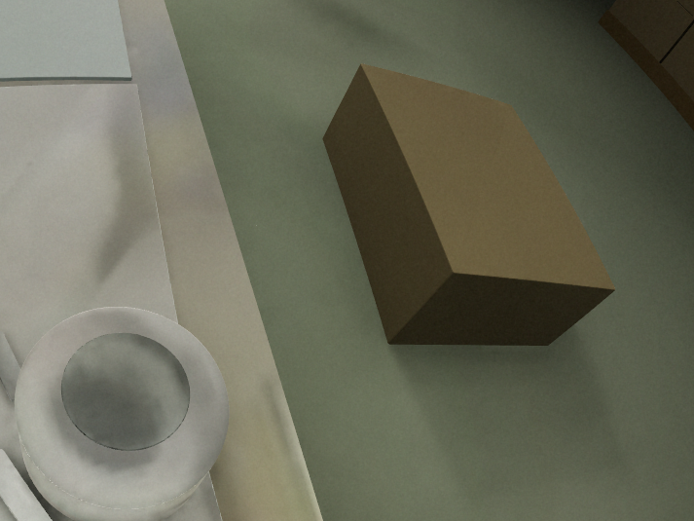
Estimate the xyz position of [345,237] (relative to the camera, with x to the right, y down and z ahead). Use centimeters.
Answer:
(-0.4, -4.6, 116.9)

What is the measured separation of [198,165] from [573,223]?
829 millimetres

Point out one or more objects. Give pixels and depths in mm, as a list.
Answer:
- small white strip (21,496): 329 mm
- squat off-white cylinder (86,508): 313 mm

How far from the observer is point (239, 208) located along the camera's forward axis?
3.605 feet

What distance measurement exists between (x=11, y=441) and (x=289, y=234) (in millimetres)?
784

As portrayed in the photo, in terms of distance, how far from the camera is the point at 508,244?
100.3 centimetres

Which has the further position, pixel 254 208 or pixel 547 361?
pixel 547 361

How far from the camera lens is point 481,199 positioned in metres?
1.053

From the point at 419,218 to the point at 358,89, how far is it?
0.366 meters

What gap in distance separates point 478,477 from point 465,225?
1.400 ft

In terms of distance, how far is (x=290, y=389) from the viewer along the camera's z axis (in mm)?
903

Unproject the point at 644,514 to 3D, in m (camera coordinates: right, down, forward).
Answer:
(0.652, 0.508, 1.070)

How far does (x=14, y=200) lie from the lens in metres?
0.483

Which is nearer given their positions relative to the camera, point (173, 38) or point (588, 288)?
point (173, 38)

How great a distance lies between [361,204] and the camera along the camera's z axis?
1.161 metres

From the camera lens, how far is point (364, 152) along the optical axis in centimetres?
116.1

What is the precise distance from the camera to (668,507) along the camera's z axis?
1.114m

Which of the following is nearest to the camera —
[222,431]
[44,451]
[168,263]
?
[44,451]
